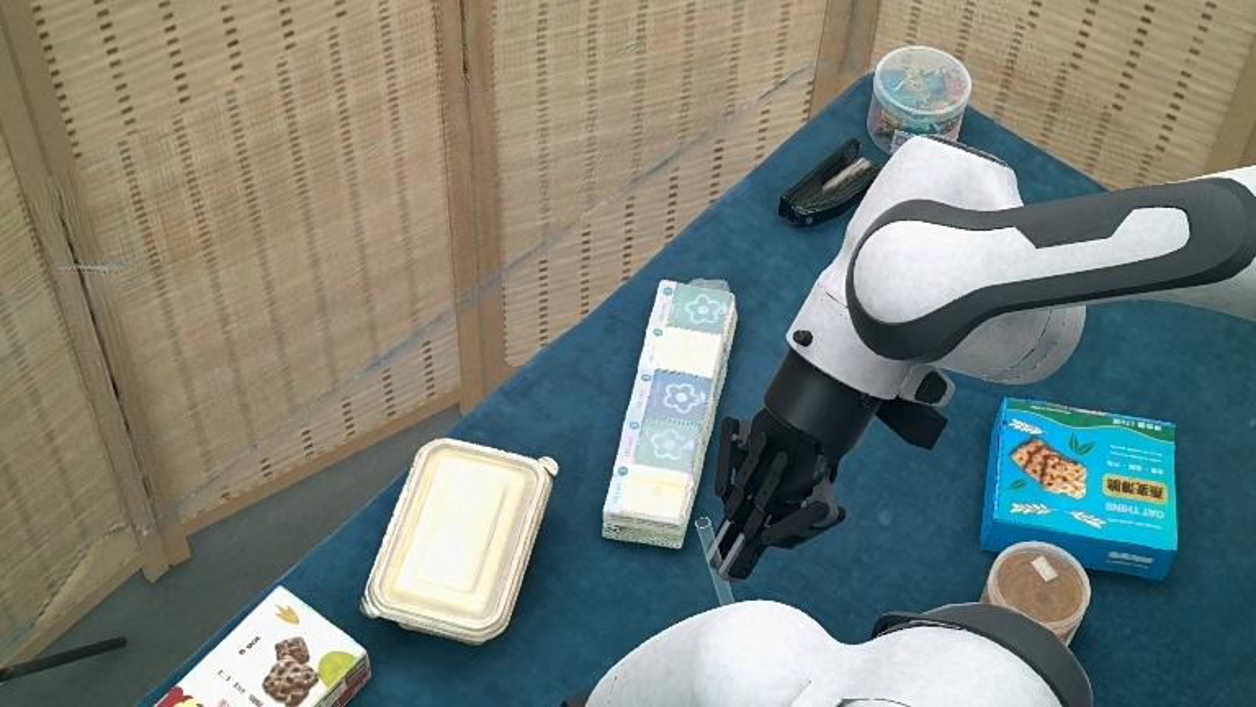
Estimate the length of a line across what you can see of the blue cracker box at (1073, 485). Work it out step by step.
Physical size ≈ 16.3 cm
Edge pixels: (987, 471), (1175, 503)
Size in pixels = √((1175 − 987)² + (503 − 471)²) = 191 px
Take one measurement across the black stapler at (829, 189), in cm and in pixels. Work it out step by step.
Physical size ≈ 5.6 cm
Edge pixels: (812, 168), (848, 211)
Size in pixels = √((848 − 812)² + (211 − 168)²) = 56 px
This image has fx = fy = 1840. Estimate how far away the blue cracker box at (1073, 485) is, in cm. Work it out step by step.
Depth = focal length × physical size ÷ size in pixels = 1840 × 16.3 ÷ 191 = 157.0 cm
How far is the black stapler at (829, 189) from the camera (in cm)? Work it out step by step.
Depth = focal length × physical size ÷ size in pixels = 1840 × 5.6 ÷ 56 = 184.0 cm
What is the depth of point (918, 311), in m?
1.11
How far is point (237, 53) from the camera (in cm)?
189.5
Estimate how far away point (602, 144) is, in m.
2.29
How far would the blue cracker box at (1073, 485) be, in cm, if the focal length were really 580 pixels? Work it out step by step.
Depth = focal length × physical size ÷ size in pixels = 580 × 16.3 ÷ 191 = 49.5 cm
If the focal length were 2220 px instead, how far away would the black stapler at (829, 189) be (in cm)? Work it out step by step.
Depth = focal length × physical size ÷ size in pixels = 2220 × 5.6 ÷ 56 = 222.0 cm
